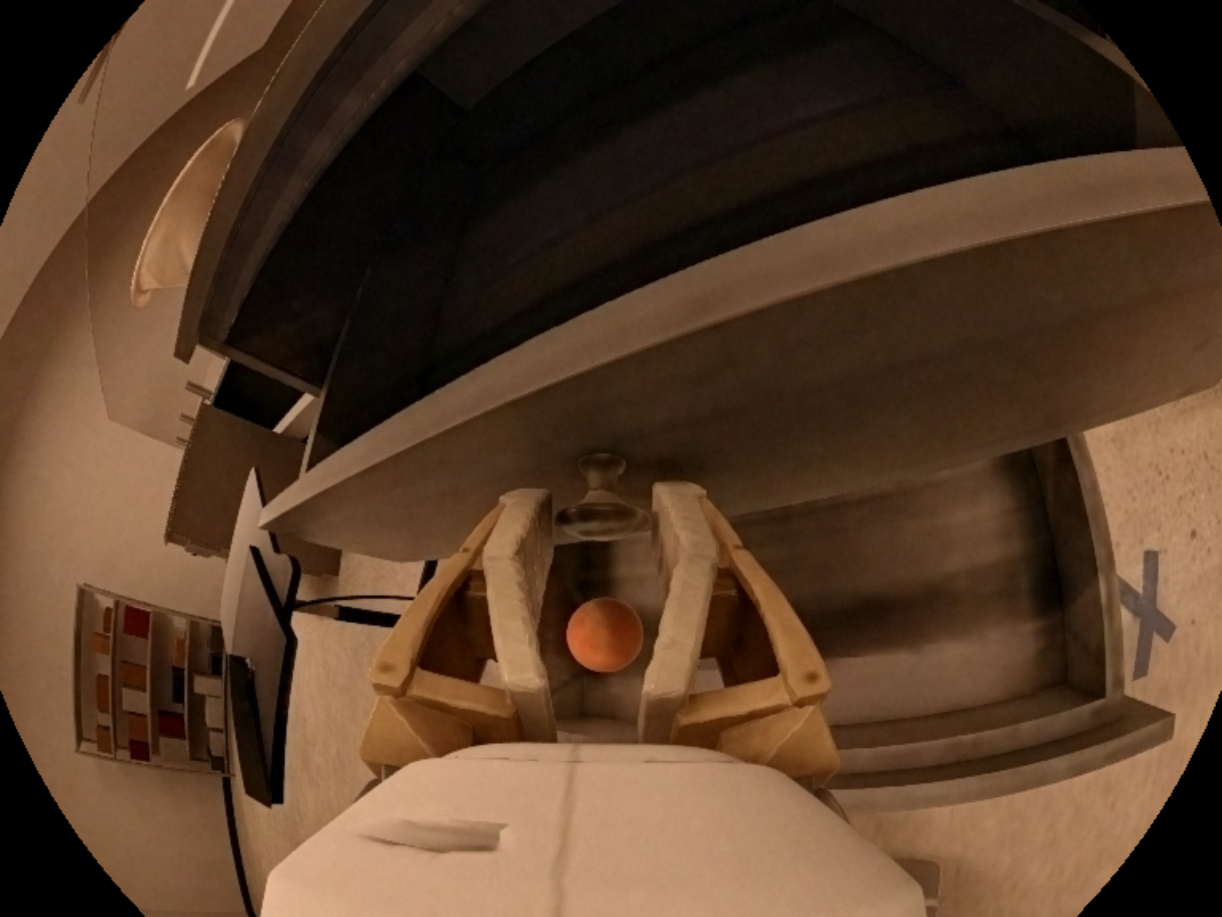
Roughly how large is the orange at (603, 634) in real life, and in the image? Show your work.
Real size ~ 7.5 cm
Opposite edges: (566, 634), (642, 634)
Size in the image = 642 - 566 = 76 px
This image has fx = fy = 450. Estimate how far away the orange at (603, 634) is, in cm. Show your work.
Depth = focal length * real size / size in the image = 450 * 7.5 / 76 = 44.4 cm
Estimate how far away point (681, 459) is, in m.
0.151
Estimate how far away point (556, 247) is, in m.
0.335
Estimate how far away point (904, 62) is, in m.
0.190
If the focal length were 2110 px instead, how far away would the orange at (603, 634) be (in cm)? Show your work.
Depth = focal length * real size / size in the image = 2110 * 7.5 / 76 = 208.2 cm
